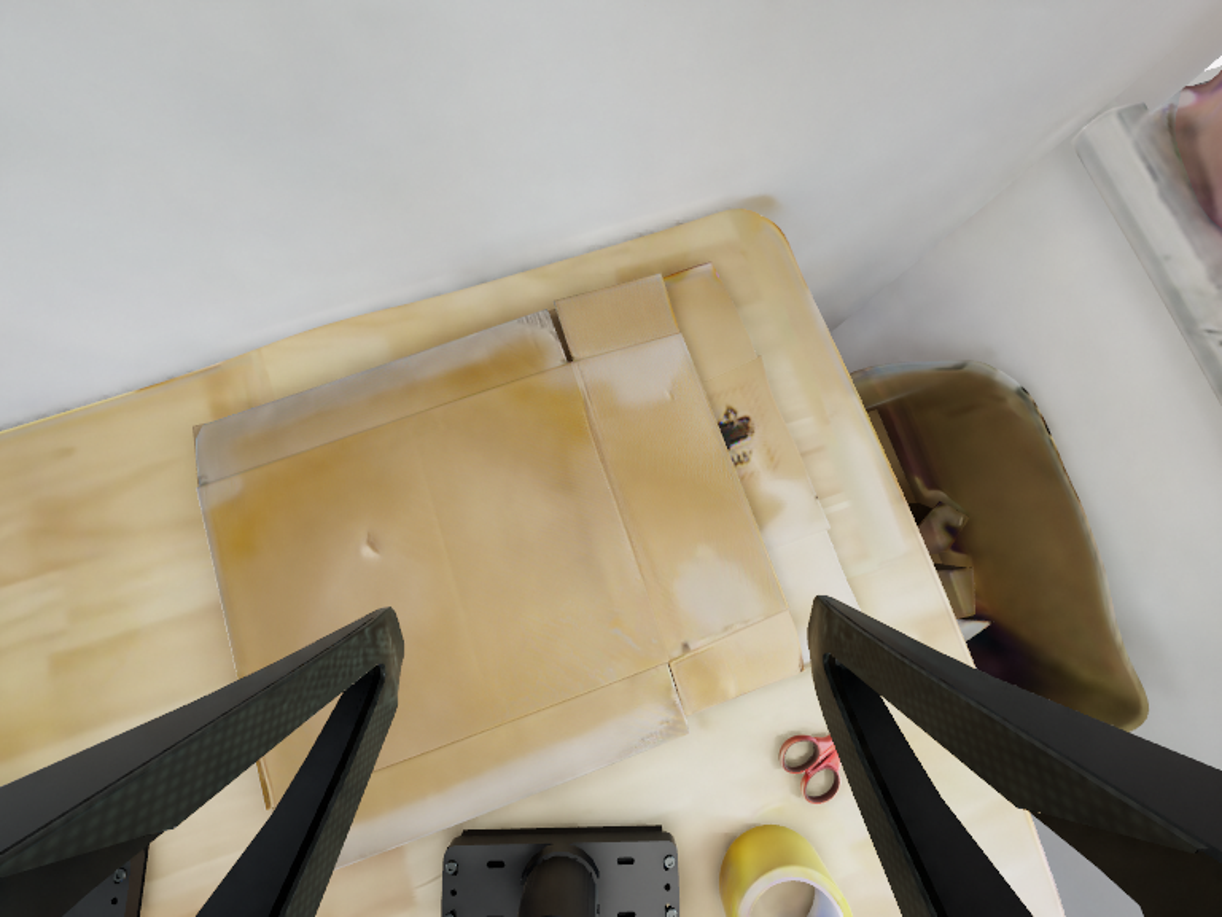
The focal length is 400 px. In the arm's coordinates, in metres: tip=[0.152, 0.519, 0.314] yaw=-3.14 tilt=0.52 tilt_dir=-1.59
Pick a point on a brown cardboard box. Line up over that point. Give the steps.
Brown cardboard box: at (530, 556)
Where the gripper would land: (606, 545)
Gap right in the image: about -0.066 m
Gap up in the image: about -0.007 m
Image right, in the arm's axes = (cos(yaw), sin(yaw)) = (cos(-3.14), sin(-3.14)) = (-1.000, -0.002)
Image up, in the arm's axes = (-sin(yaw), cos(yaw)) = (0.002, -1.000)
Move = gap right * image right + gap up * image up = -0.066 * (-1.000, -0.002) + (-0.007) * (0.002, -1.000) = (0.066, 0.007) m
Target = tip + move = (0.152, 0.519) + (0.066, 0.007) = (0.218, 0.526) m
Distance to move = sqrt(0.066^2 + 0.007^2) = 0.066 m
Lined up before moving (within 0.02 m)? 0.066 >= 0.02, so no
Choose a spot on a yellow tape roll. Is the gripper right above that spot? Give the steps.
Yellow tape roll: at (767, 865)
Where the gripper would land: (606, 545)
Gap right in the image: about 0.125 m
Gap up in the image: about -0.259 m
Image right, in the arm's axes = (cos(yaw), sin(yaw)) = (cos(-3.14), sin(-3.14)) = (-1.000, -0.002)
Image up, in the arm's axes = (-sin(yaw), cos(yaw)) = (0.002, -1.000)
Move = gap right * image right + gap up * image up = 0.125 * (-1.000, -0.002) + (-0.259) * (0.002, -1.000) = (-0.126, 0.259) m
Target = tip + move = (0.152, 0.519) + (-0.126, 0.259) = (0.026, 0.778) m
Distance to move = sqrt((-0.126)^2 + 0.259^2) = 0.288 m
Lined up (within 0.02 m)? 0.288 >= 0.02, so no
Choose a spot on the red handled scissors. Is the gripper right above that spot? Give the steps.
Red handled scissors: at (823, 749)
Where the gripper would land: (606, 545)
Gap right in the image: about 0.194 m
Gap up in the image: about -0.191 m
Image right, in the arm's axes = (cos(yaw), sin(yaw)) = (cos(-3.14), sin(-3.14)) = (-1.000, -0.002)
Image up, in the arm's axes = (-sin(yaw), cos(yaw)) = (0.002, -1.000)
Move = gap right * image right + gap up * image up = 0.194 * (-1.000, -0.002) + (-0.191) * (0.002, -1.000) = (-0.194, 0.191) m
Target = tip + move = (0.152, 0.519) + (-0.194, 0.191) = (-0.042, 0.710) m
Distance to move = sqrt((-0.194)^2 + 0.191^2) = 0.272 m
Lined up (within 0.02 m)? 0.272 >= 0.02, so no
